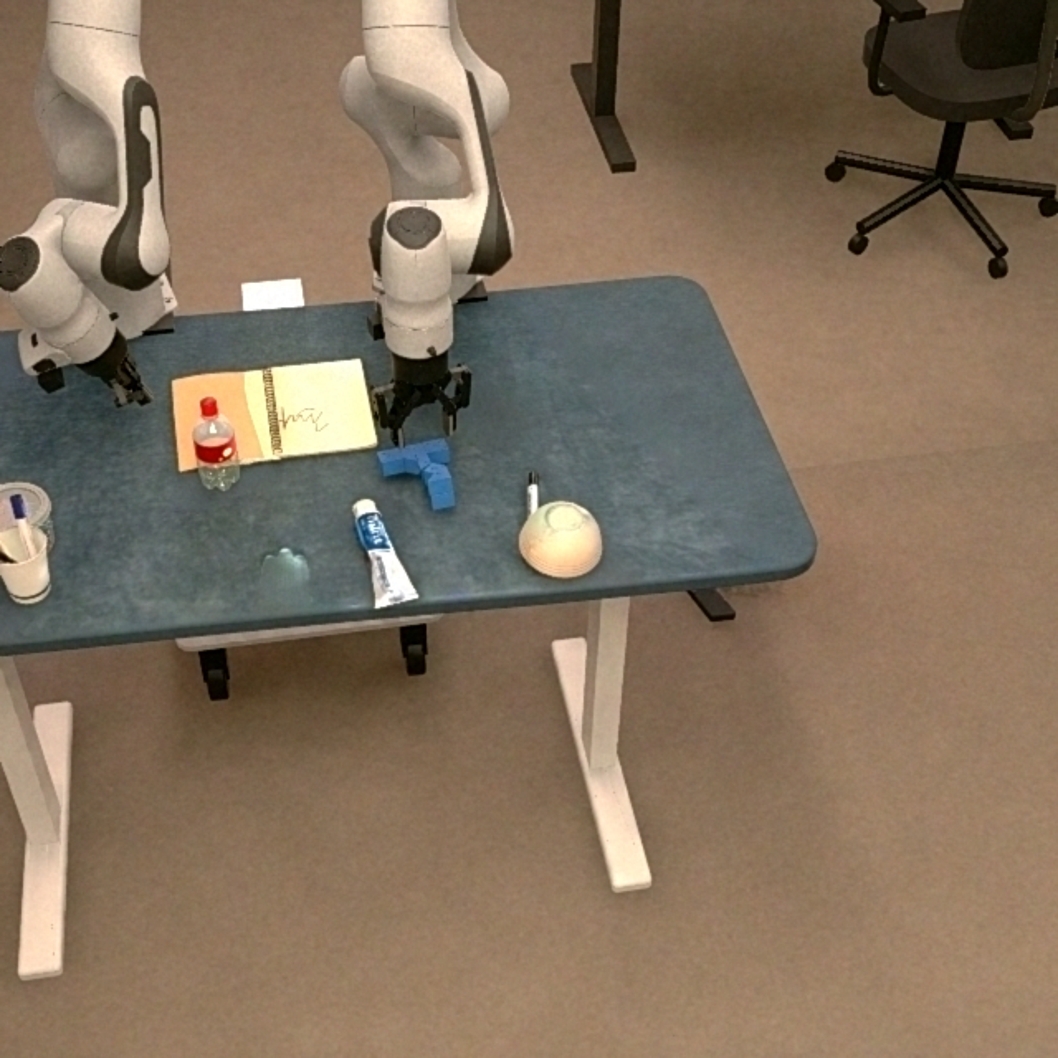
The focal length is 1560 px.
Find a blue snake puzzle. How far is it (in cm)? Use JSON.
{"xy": [424, 463], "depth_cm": 217.9}
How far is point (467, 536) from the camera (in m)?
2.129
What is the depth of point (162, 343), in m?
2.433
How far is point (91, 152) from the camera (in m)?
2.150
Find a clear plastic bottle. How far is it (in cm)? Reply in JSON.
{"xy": [212, 470], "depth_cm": 214.8}
